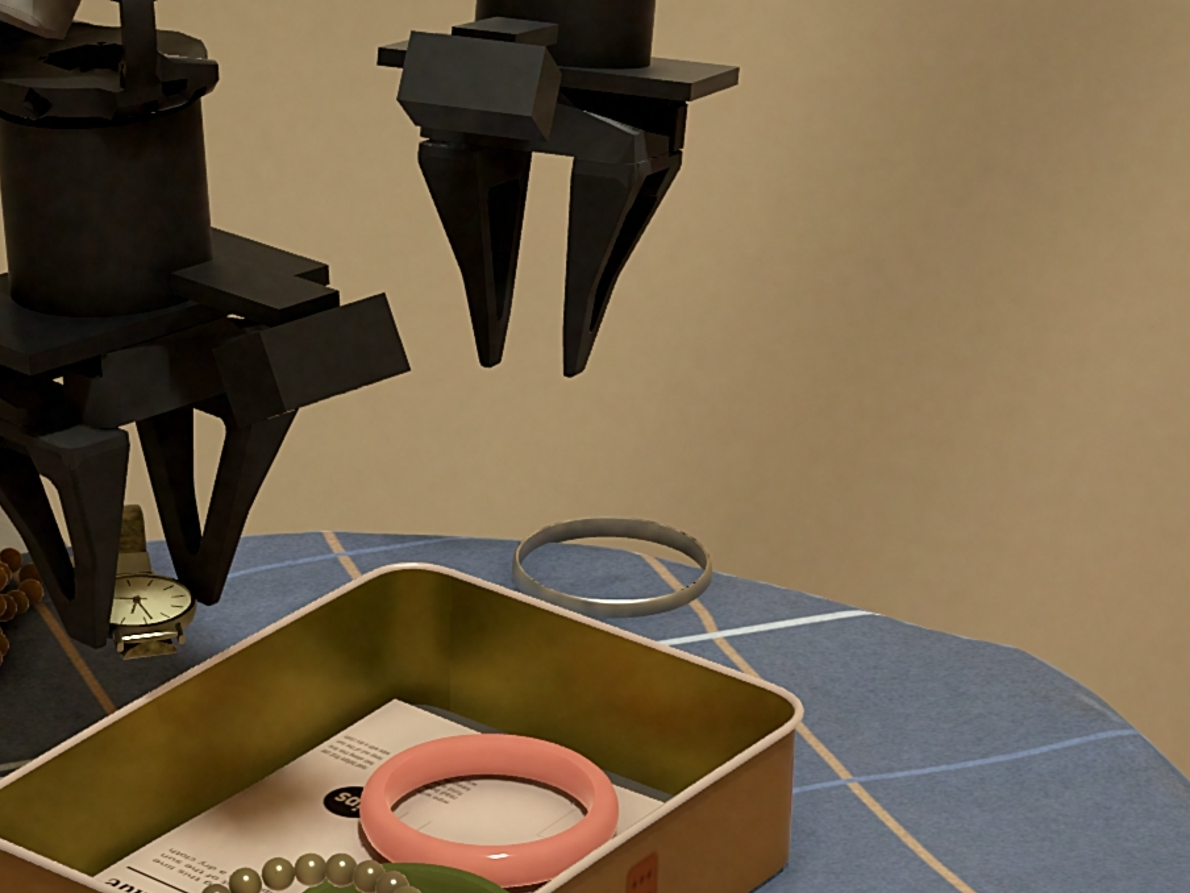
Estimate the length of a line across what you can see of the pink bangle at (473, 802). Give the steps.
Physical span ~ 7.5 cm
Edges: (368, 778), (613, 834)
Apparent span = sqrt((613 - 368)**2 + (834 - 778)**2) = 251 px
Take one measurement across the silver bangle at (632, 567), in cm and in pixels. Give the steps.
Physical span ~ 6.5 cm
Edges: (512, 567), (712, 567)
Apparent span = 712 - 512 = 200 px
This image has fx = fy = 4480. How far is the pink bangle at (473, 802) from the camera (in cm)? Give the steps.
Distance from the camera = focal length * physical span / apparent span = 4480 * 7.5 / 251 = 133.9 cm
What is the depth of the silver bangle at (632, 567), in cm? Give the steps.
Distance from the camera = focal length * physical span / apparent span = 4480 * 6.5 / 200 = 145.6 cm
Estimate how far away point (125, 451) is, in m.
1.22
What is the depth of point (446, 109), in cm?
133.6
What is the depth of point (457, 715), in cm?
137.4
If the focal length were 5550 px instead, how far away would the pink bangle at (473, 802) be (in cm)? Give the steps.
Distance from the camera = focal length * physical span / apparent span = 5550 * 7.5 / 251 = 165.8 cm
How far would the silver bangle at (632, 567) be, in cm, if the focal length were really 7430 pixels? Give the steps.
Distance from the camera = focal length * physical span / apparent span = 7430 * 6.5 / 200 = 241.5 cm
